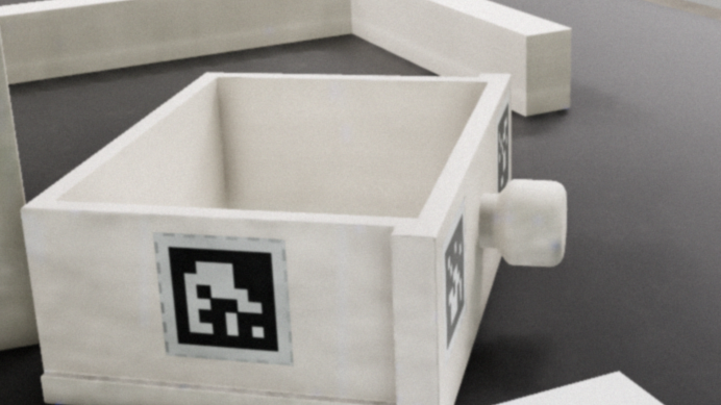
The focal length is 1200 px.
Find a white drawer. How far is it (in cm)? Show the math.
Location: (174, 269)
Endpoints: (27, 258), (561, 261)
Apparent span = √((561 − 27)² + (261 − 258)²) = 534 px
Real span ≈ 11.0 cm
Distance from the camera = focal length × real span ÷ apparent span = 1200 × 11.0 ÷ 534 = 24.7 cm
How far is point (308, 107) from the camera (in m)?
0.314
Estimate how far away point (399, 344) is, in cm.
21.5
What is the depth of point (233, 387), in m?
0.231
